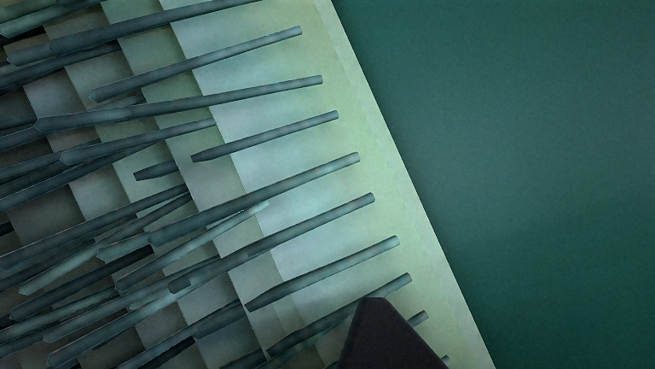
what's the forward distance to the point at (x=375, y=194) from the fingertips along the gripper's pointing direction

17 millimetres

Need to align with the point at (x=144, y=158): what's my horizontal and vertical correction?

39 millimetres left / 27 millimetres up

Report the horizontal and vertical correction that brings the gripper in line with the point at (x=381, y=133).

3 millimetres right / 27 millimetres up

